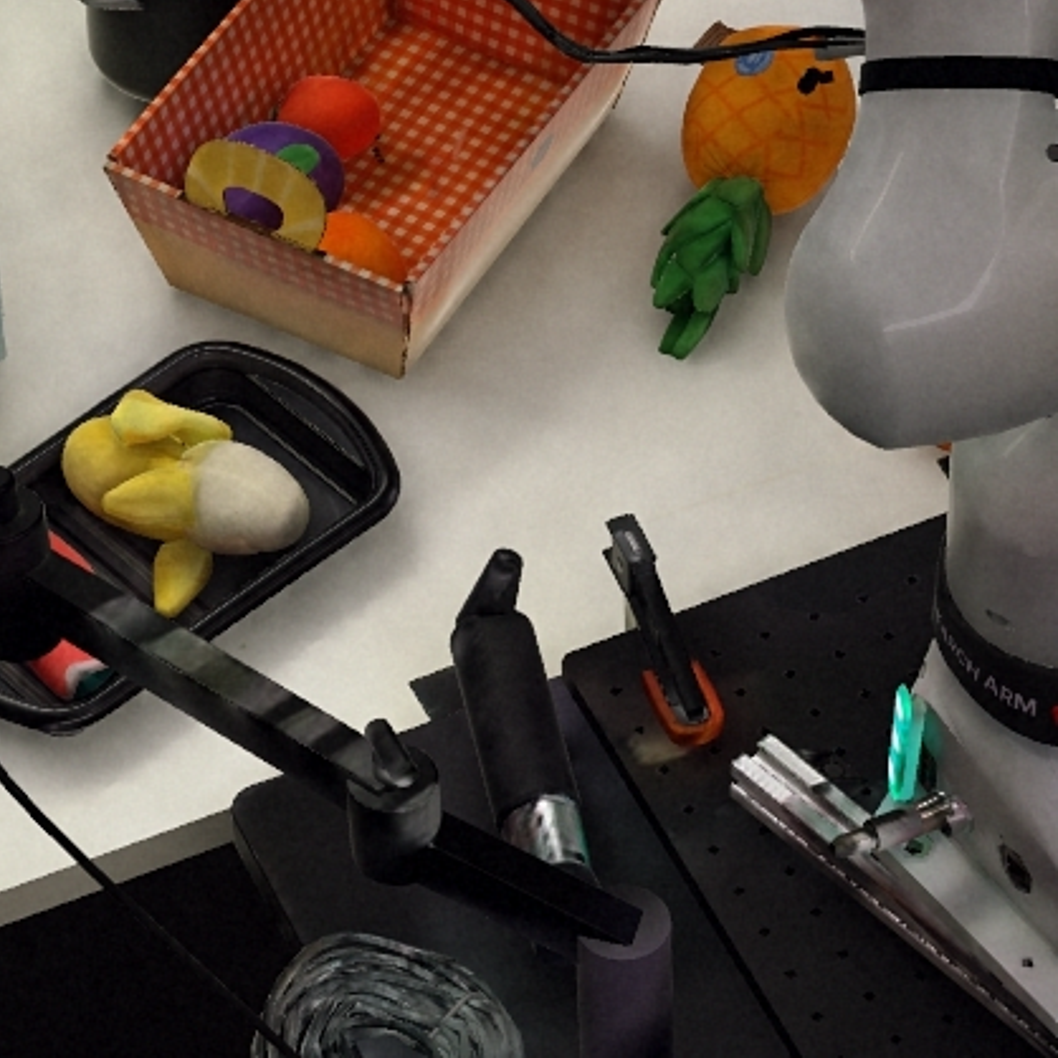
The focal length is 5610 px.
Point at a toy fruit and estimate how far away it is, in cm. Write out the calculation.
Position in the image: (137, 451)
Opposite edges: (121, 398), (232, 554)
Size in the image = sqrt((232 - 121)^2 + (554 - 398)^2) = 191 px
Physical size ≈ 9.3 cm
Distance from the camera = focal length * physical size / size in the image = 5610 * 9.3 / 191 = 273.2 cm
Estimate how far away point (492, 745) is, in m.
2.53
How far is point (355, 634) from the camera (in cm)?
270.7
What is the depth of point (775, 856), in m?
2.50
